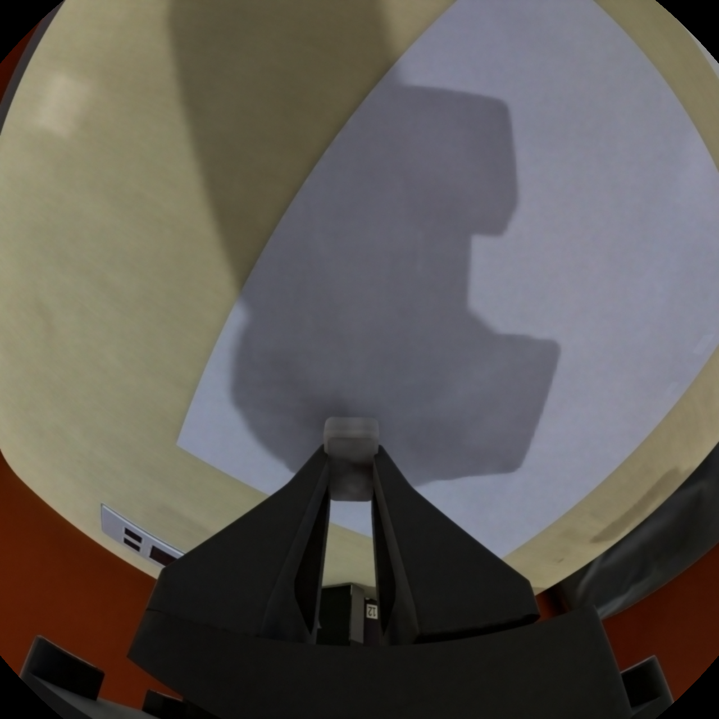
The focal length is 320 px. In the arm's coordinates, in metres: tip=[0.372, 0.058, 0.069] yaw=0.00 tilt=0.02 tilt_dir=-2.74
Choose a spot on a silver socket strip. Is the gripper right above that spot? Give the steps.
Silver socket strip: at (139, 545)
Where the gripper would land: (353, 425)
Gap right in the picture ~ -0.184 m
Gap up in the picture ~ -0.155 m
Picture right, in the arm's axes = (cos(yaw), sin(yaw)) = (cos(0.00), sin(0.00)) = (1.000, 0.000)
Picture up, in the arm's axes = (-sin(yaw), cos(yaw)) = (0.000, 1.000)
Move = gap right * picture right + gap up * picture up = -0.184 * (1.000, 0.000) + (-0.155) * (0.000, 1.000) = (-0.184, -0.155) m
Target = tip + move = (0.372, 0.058) + (-0.184, -0.155) = (0.188, -0.097) m
Length of the move = sqrt((-0.184)**2 + (-0.155)**2) = 0.241 m
Lined up (within 0.02 m)? 0.241 >= 0.02, so no
